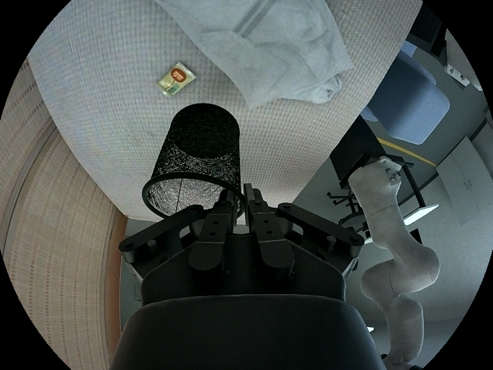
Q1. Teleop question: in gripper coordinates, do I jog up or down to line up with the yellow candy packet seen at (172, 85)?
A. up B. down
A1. A.

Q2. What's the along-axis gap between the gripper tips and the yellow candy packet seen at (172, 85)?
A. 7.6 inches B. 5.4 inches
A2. B.

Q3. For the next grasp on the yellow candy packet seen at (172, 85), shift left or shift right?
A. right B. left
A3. B.

